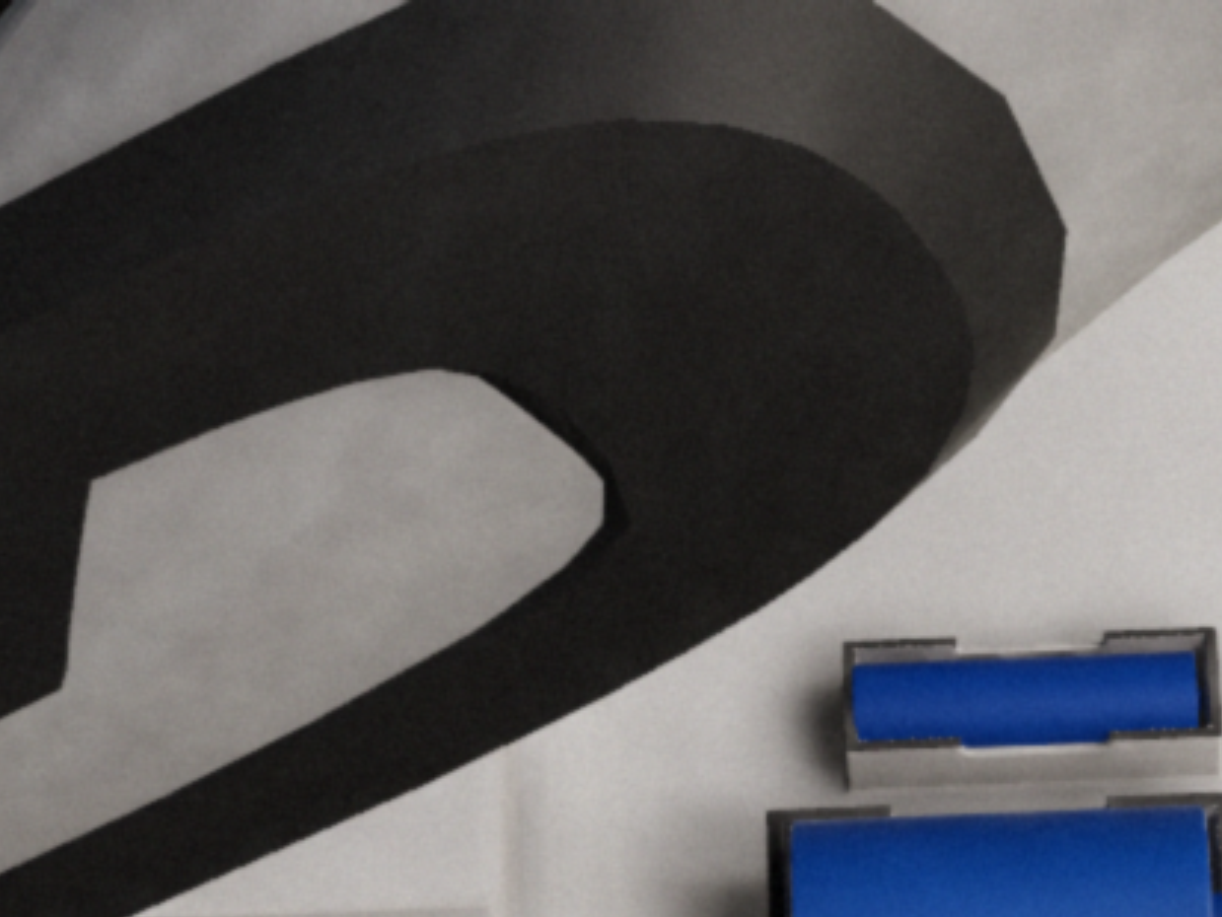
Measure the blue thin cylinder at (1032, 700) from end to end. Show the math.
True size ≈ 5.0 cm
Edges: (852, 708), (1201, 694)
Size in pixels = sqrt((1201 - 852)^2 + (708 - 694)^2) = 349 px
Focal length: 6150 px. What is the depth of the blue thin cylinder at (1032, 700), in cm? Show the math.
Depth = focal length * true size / size in pixels = 6150 * 5.0 / 349 = 88.1 cm
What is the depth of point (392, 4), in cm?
42.6
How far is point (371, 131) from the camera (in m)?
0.423
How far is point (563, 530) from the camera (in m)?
0.448
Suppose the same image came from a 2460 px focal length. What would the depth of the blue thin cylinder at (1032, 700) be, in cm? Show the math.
Depth = focal length * true size / size in pixels = 2460 * 5.0 / 349 = 35.2 cm
